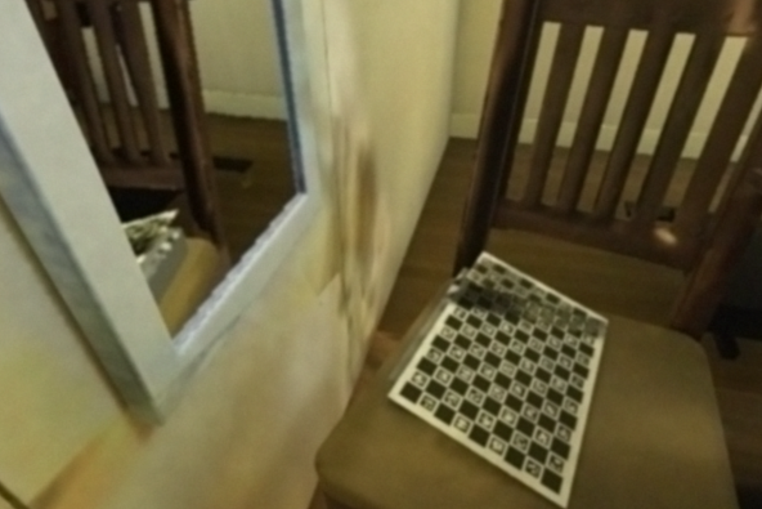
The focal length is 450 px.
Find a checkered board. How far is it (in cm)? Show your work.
Location: (494, 380)
Edges: (437, 320), (586, 415)
Apparent size = sqrt((586 - 437)**2 + (415 - 320)**2) = 177 px
Physical size ~ 19.3 cm
Depth = focal length * physical size / apparent size = 450 * 19.3 / 177 = 49.1 cm
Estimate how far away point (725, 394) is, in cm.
112.1
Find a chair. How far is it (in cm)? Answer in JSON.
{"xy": [635, 500], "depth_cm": 42.2}
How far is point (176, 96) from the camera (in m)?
0.34
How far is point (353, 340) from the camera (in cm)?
104.4
